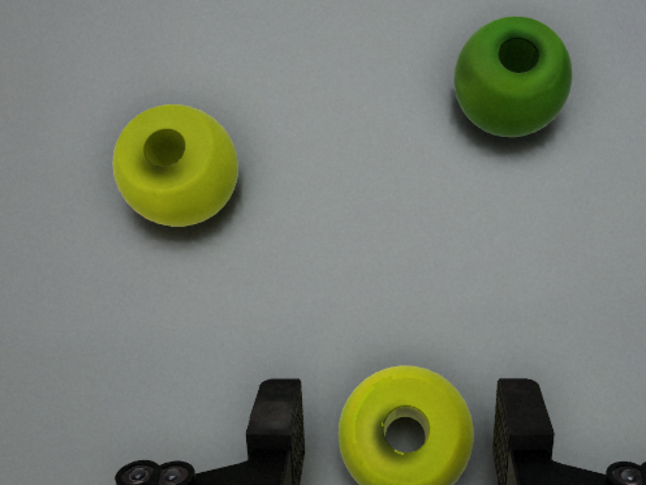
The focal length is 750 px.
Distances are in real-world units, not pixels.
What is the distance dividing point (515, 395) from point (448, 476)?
0.073ft

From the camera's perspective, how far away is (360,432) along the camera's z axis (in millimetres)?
149

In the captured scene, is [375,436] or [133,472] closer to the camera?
[133,472]

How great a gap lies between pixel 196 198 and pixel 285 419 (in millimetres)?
60

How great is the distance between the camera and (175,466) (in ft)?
0.41

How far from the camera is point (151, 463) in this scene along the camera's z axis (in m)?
0.13

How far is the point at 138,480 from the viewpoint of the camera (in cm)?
12.4

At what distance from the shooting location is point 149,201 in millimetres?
173

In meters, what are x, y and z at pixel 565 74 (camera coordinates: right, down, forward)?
(0.056, -0.039, 0.173)

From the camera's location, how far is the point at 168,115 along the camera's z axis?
17.6 cm

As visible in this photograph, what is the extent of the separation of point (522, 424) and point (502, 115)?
76mm

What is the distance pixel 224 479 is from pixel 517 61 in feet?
0.39

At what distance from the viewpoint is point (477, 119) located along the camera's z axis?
7.08 inches

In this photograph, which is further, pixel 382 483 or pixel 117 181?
pixel 117 181

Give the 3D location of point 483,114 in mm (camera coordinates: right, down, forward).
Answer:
(38, -30, 177)

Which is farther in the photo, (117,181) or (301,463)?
(117,181)

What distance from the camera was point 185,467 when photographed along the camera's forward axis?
0.13 metres
